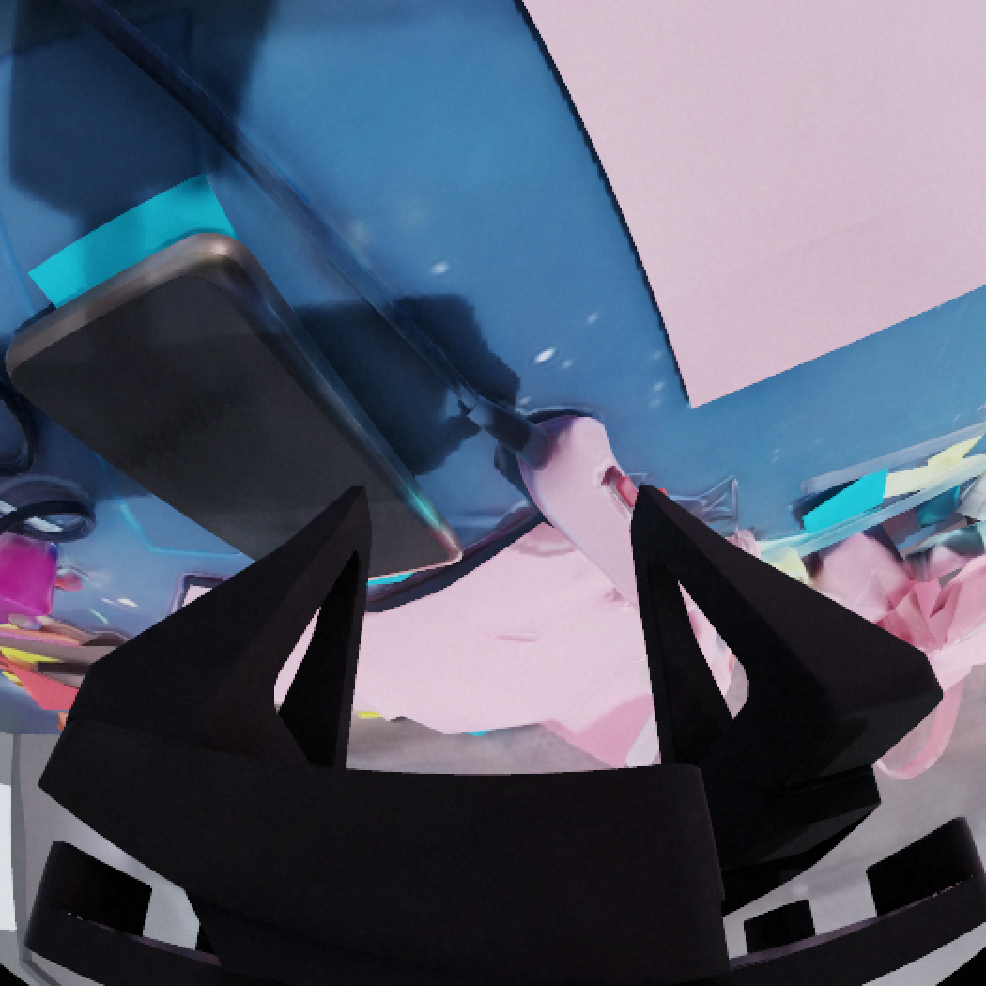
Q1. Robot, is the black smartphone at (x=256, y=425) under 4 centimeters from your finger tips? Yes or no?
A1. No

Q2. How far from the tips of my gripper is the spot at (x=921, y=633)?
A2. 32.3 centimeters

Q3. how far left-right is the pink paper craft @ (x=966, y=613) relative to the hand
A3. Right 30.2 centimeters

Q4. What forward distance along the tool axis separates the fingertips from the spot at (x=594, y=61)?
A4. 1.4 centimeters

